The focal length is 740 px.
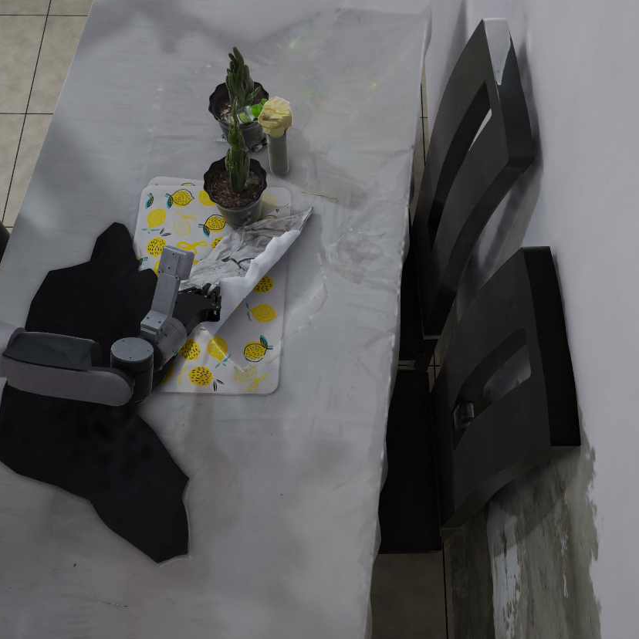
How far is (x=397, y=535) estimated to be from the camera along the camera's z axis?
58.96 inches

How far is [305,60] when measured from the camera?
1.63 meters

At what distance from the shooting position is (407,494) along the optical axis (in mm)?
1533

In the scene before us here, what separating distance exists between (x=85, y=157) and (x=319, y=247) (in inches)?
20.77

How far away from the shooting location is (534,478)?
116.3 cm

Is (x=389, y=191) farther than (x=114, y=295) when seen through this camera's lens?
Yes

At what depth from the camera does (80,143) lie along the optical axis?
1539 millimetres

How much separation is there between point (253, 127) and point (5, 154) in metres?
1.37

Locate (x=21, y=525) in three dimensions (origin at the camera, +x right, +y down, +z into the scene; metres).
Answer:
(-0.494, 0.341, 1.213)

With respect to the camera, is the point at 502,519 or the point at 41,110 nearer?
the point at 502,519

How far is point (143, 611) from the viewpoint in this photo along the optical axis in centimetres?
115.6

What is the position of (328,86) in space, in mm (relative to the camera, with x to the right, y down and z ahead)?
(19, -500, 1600)

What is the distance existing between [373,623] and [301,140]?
3.914 ft

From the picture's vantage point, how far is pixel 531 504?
46.32 inches

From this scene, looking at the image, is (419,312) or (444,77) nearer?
(419,312)

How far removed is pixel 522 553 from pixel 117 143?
43.80 inches

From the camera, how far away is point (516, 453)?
103.5 centimetres
